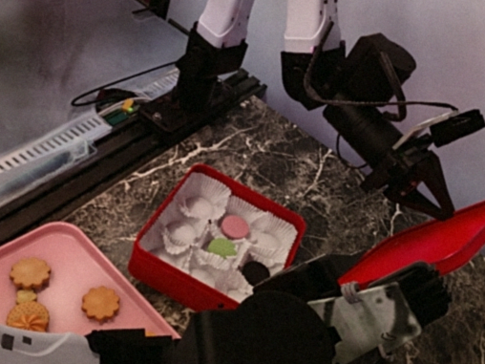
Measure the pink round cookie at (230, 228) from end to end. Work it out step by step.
True size ≈ 4.3 cm
Edges: (220, 228), (249, 228)
Apparent size = 249 - 220 = 29 px
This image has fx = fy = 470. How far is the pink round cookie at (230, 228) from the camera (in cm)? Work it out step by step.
Distance from the camera = focal length * true size / apparent size = 470 * 4.3 / 29 = 69.7 cm
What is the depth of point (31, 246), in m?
0.574
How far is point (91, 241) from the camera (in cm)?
61.0
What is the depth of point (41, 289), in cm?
54.2
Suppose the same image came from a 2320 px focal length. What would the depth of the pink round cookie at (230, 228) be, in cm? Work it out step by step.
Distance from the camera = focal length * true size / apparent size = 2320 * 4.3 / 29 = 344.0 cm
